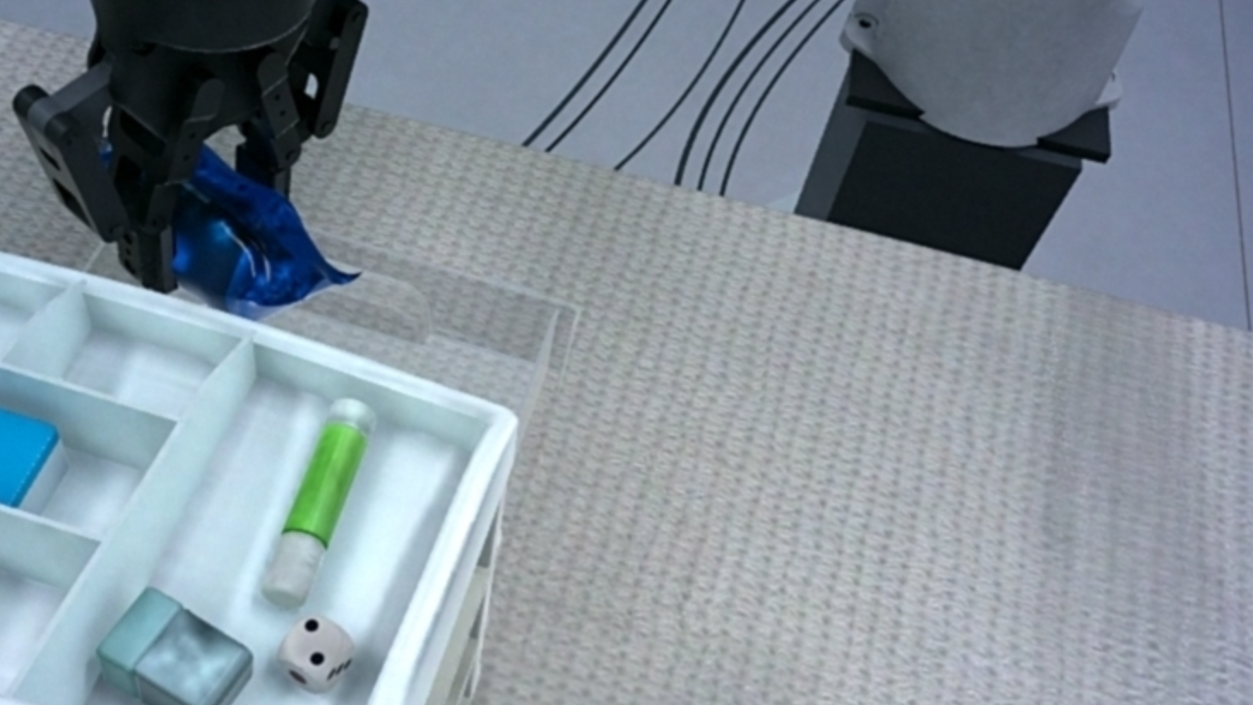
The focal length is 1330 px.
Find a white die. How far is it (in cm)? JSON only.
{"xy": [320, 669], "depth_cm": 37.2}
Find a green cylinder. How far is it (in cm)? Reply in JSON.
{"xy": [308, 550], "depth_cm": 39.4}
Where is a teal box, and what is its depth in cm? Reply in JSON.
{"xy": [154, 651], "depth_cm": 36.0}
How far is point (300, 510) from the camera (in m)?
0.401
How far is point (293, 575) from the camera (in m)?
0.389
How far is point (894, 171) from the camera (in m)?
0.869
